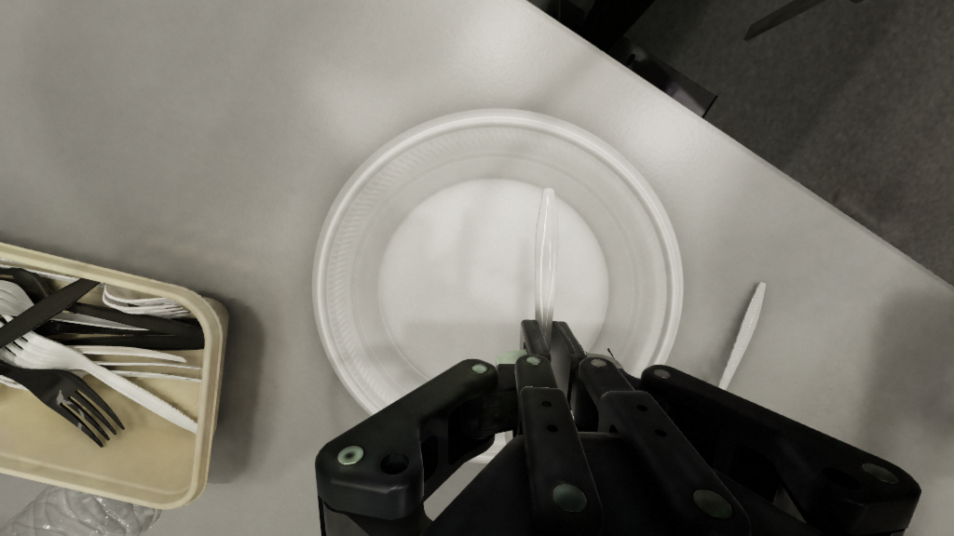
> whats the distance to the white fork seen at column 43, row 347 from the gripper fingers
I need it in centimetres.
31.5
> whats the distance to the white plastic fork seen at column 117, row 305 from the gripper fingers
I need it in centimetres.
26.4
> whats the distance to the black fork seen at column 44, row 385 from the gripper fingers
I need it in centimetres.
32.5
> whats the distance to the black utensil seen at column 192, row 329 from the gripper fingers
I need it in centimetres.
22.7
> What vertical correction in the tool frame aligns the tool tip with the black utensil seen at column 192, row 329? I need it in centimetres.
down 2.5
